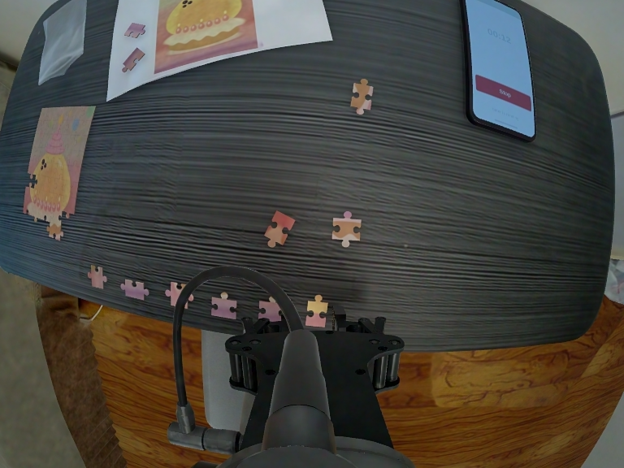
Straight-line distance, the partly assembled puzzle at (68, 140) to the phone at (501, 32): 44.4 centimetres.
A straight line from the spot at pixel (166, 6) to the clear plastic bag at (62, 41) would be 15.1 centimetres long.
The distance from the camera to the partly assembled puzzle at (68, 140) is 20.7 centimetres.
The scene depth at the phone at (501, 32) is 18.9 centimetres.
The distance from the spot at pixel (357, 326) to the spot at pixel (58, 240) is 29.5 centimetres.
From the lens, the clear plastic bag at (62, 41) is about 19.4 centimetres away.
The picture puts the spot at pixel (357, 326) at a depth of 17.5 centimetres.
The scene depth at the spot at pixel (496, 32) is 18.9 centimetres.
